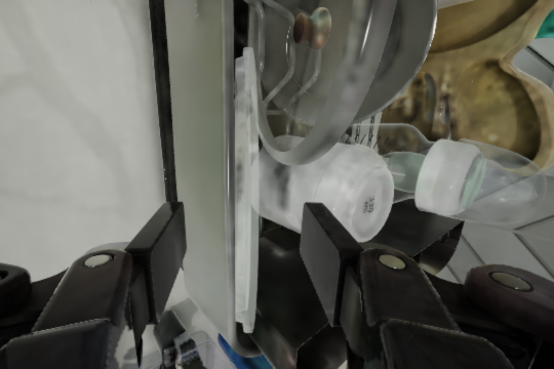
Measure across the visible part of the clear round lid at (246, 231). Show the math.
True size ~ 12.0 cm
Edges: (246, 47), (246, 333)
Size in the image = 333 - 47 = 286 px
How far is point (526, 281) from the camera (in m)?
0.047
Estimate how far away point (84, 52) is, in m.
0.192
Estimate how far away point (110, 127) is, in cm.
21.3
